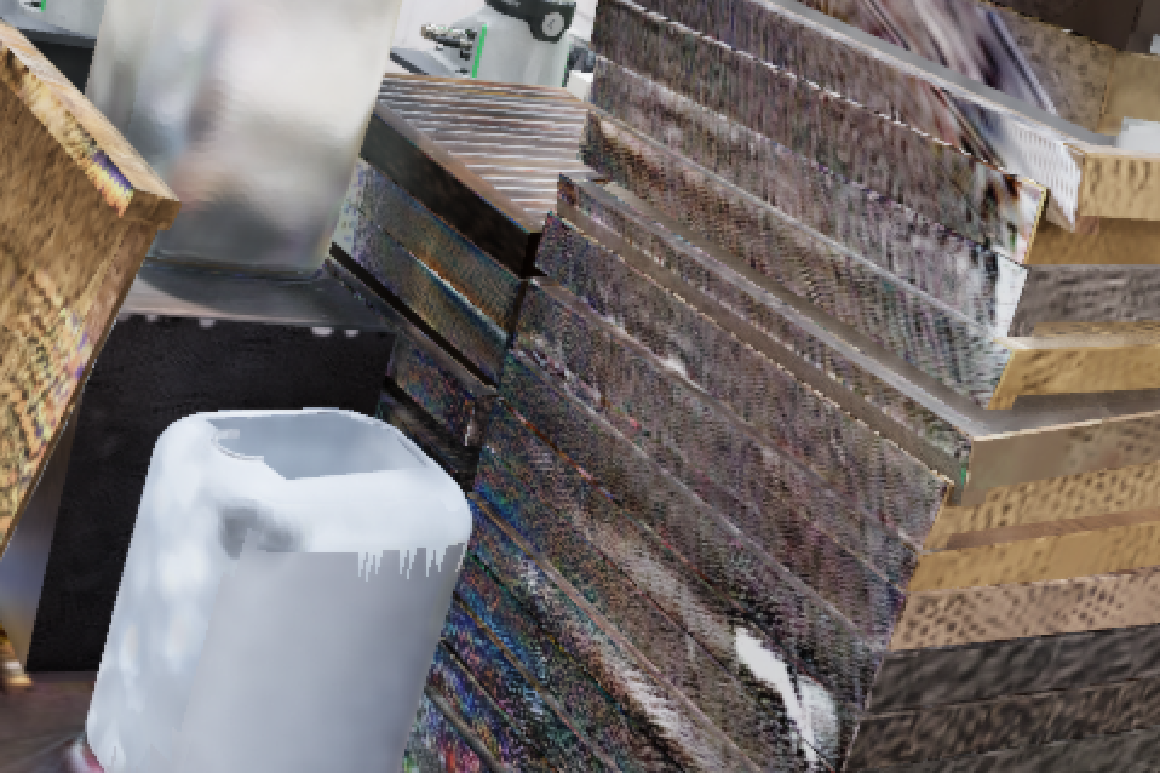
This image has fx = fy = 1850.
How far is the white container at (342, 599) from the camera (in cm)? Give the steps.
Real span ≈ 30.2 cm
Opposite edges: (126, 566), (438, 643)
Span in the image = √((438 − 126)² + (643 − 566)²) = 321 px
Depth = focal length × real span ÷ span in the image = 1850 × 30.2 ÷ 321 = 174.0 cm
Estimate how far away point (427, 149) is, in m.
1.97
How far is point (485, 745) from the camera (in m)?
1.80
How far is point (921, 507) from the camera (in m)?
1.34
